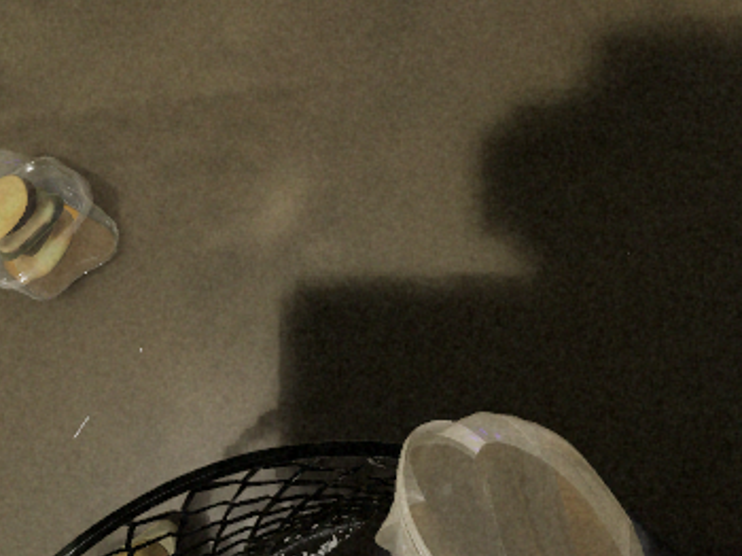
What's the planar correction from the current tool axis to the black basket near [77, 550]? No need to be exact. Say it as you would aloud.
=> left eight centimetres / down two centimetres
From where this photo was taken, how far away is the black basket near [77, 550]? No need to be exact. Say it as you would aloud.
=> fourteen centimetres
